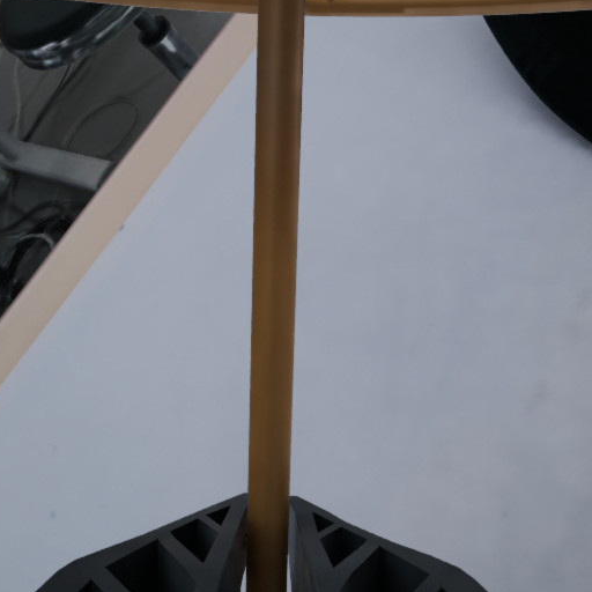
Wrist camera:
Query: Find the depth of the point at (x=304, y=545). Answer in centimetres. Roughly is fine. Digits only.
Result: 9
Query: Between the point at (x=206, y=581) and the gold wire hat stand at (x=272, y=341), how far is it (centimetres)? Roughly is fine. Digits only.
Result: 3
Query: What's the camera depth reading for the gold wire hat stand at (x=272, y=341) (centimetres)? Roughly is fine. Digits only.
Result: 9
